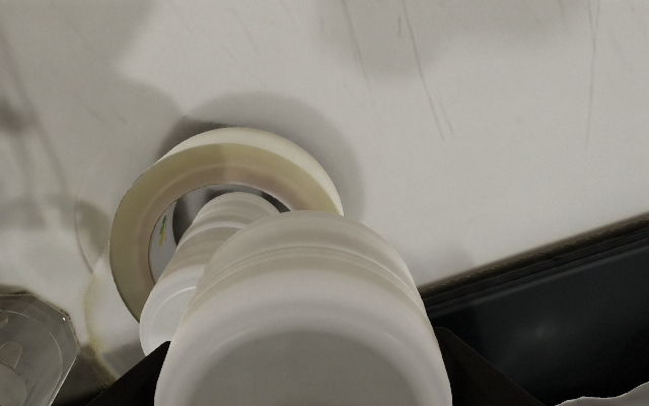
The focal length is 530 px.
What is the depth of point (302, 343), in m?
0.084
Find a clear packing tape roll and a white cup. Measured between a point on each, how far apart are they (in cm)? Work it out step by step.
Clear packing tape roll: pixel (145, 250), depth ≈ 24.5 cm
White cup: pixel (223, 231), depth ≈ 22.8 cm
Difference across the image ≈ 4.1 cm
Depth difference = 24.5 − 22.8 = 1.7 cm
Distance = √(difference across the image² + depth difference²) = √(4.1² + 1.7²) = 4.4 cm
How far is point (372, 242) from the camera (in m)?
0.111
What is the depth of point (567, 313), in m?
0.290
